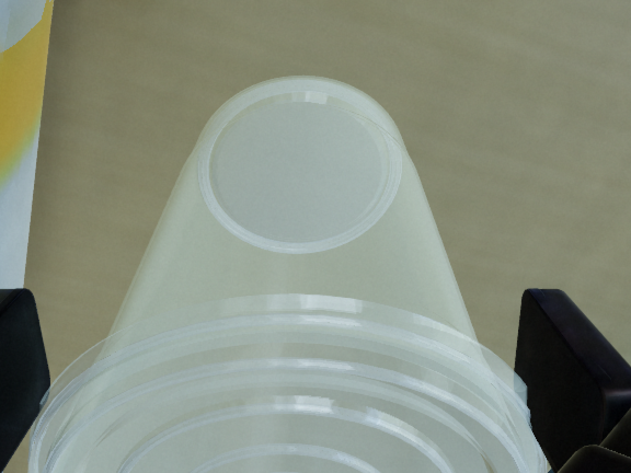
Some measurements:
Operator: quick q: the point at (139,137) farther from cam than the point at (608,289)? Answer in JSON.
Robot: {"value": false}
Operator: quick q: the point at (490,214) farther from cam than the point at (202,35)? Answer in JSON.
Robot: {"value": true}
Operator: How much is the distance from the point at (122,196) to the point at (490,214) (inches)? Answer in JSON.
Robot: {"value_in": 4.7}
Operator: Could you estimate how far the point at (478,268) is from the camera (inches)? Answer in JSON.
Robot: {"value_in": 9.8}
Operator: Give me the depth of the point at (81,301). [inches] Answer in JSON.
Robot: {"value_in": 10.1}
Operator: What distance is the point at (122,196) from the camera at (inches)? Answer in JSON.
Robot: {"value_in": 9.0}
